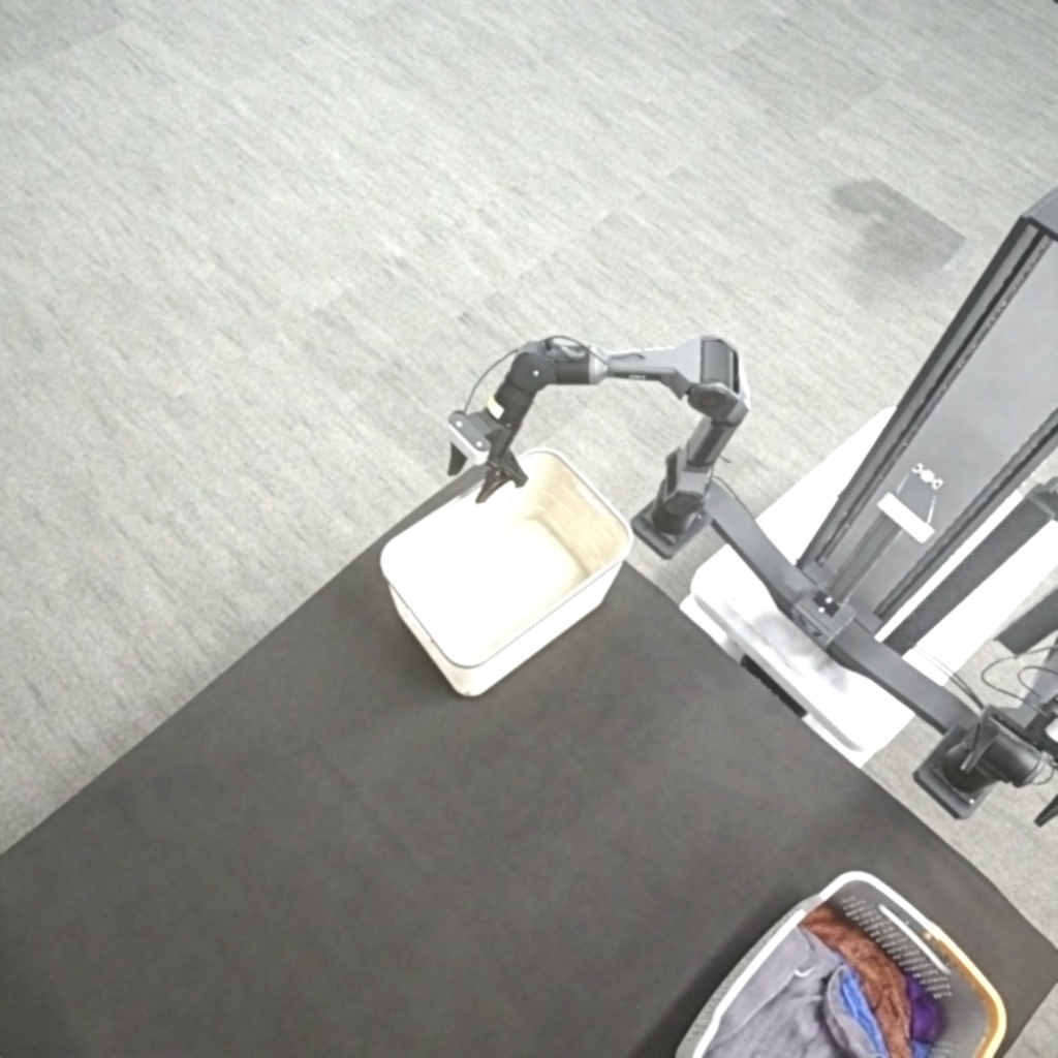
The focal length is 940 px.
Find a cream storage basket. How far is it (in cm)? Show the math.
Pixel: (449, 561)
Opposite edges: (414, 633), (600, 493)
Size in the image = √((600 - 414)² + (633 - 493)²) = 233 px
Real size ≈ 36.9 cm
Depth = focal length · real size / size in the image = 940 · 36.9 / 233 = 148.9 cm
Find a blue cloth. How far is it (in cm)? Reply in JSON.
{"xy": [858, 1005], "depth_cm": 129.5}
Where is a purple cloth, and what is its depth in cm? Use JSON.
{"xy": [925, 1024], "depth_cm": 128.8}
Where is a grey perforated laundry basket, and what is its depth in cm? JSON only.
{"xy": [974, 1019], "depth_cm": 122.3}
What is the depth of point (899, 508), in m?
1.226
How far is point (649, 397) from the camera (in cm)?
277.6
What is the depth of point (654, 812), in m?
1.462
